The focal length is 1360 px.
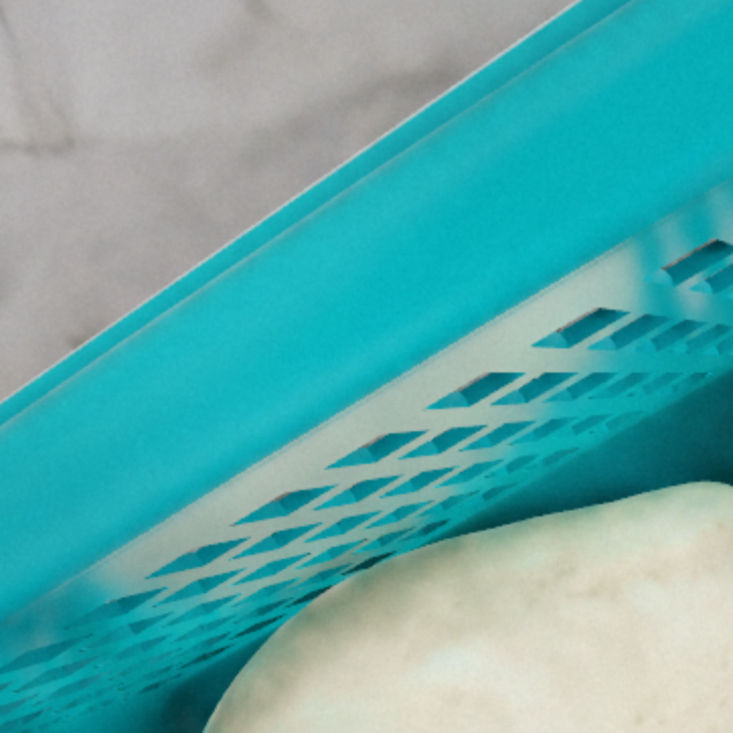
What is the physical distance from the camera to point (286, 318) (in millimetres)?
96

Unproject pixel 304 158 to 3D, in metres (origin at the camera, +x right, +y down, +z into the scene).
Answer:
(-0.009, -0.032, 0.209)

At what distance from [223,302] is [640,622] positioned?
86 mm

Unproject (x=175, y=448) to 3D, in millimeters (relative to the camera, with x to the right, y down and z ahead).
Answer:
(-14, 6, 101)

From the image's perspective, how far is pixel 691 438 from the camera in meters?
0.19

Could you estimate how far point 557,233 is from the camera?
0.289 feet

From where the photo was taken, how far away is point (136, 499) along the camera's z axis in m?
0.10

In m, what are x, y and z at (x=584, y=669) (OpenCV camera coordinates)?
(0.026, 0.036, 0.160)

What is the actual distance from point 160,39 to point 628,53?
14.1 cm

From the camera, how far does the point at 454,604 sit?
168 mm

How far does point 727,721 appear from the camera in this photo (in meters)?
0.16

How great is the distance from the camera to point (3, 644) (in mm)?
121

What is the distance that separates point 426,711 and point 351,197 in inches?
3.30

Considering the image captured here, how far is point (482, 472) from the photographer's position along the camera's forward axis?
6.42 inches

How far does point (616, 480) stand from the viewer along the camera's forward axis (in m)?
0.20

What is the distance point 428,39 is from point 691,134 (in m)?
0.12
